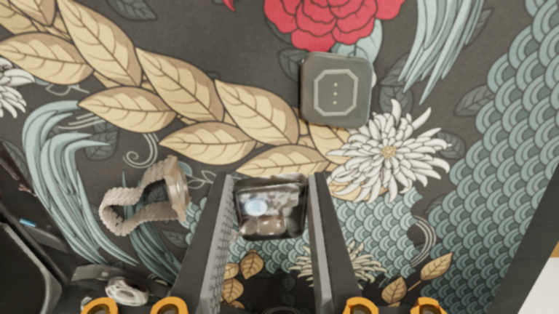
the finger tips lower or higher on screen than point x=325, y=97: lower
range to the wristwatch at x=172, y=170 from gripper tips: 71 mm
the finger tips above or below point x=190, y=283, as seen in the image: above
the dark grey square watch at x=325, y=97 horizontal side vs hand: right
